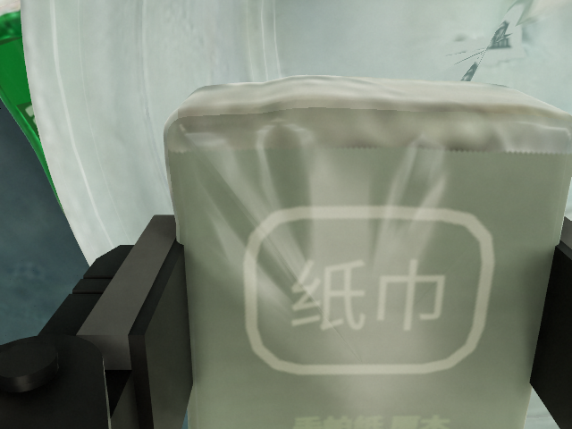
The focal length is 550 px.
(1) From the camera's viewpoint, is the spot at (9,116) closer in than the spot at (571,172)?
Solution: No.
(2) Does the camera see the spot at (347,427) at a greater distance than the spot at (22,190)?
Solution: No.
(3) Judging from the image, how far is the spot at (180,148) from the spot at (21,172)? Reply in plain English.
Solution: Looks like 0.180 m.
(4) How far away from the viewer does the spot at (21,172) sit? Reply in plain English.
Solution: The spot at (21,172) sits about 0.223 m away.
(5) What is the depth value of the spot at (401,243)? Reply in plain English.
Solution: Somewhere near 0.073 m.
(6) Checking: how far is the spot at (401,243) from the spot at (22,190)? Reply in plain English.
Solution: That's roughly 0.196 m.
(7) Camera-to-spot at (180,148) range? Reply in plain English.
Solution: 0.068 m, roughly.
